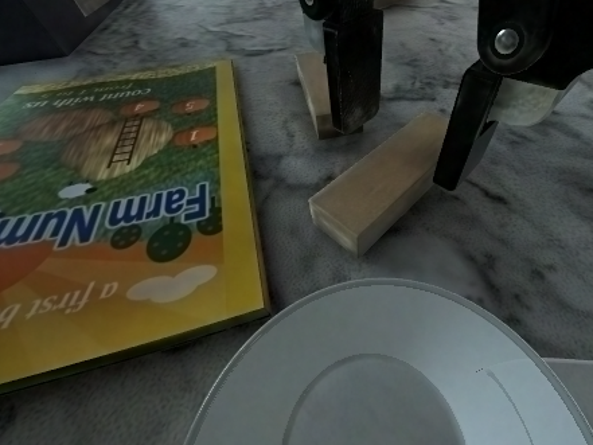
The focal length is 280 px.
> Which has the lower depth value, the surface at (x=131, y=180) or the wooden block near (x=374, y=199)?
The wooden block near (x=374, y=199).
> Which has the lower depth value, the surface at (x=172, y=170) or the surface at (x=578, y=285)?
The surface at (x=578, y=285).
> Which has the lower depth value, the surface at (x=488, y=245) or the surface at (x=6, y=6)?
The surface at (x=488, y=245).
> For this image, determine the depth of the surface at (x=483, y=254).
About 9.0cm.
